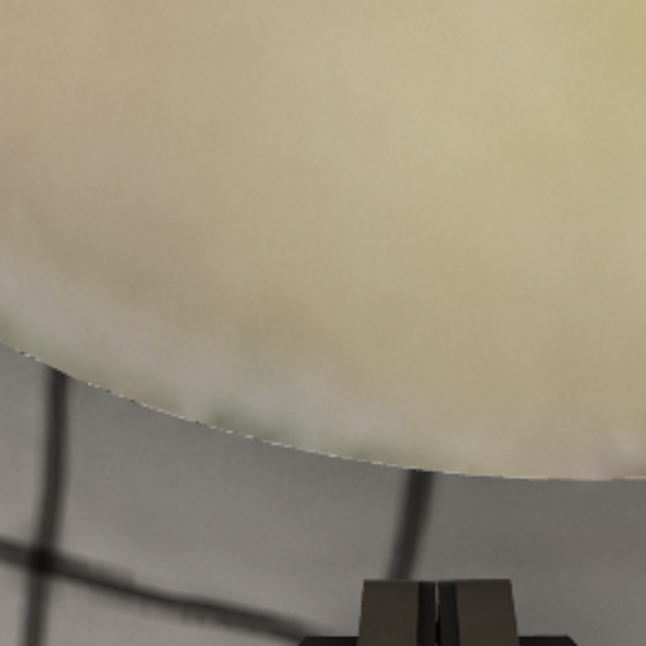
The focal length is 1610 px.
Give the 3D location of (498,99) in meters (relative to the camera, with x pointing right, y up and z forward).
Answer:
(0.015, 0.019, 0.136)

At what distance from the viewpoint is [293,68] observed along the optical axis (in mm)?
138

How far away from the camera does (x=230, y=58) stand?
0.138 metres

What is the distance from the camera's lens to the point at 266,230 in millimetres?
140

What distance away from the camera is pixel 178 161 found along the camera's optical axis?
13.9 centimetres

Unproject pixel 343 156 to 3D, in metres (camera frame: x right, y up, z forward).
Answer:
(0.002, 0.014, 0.139)

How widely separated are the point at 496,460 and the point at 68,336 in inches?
1.52

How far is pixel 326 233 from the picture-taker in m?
0.140

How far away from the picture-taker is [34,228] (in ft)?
0.454

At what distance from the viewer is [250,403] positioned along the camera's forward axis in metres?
0.142

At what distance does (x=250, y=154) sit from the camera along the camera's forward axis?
0.139m

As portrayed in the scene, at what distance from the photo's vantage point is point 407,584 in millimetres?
148

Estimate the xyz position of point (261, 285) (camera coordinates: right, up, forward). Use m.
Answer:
(-0.005, 0.003, 0.141)
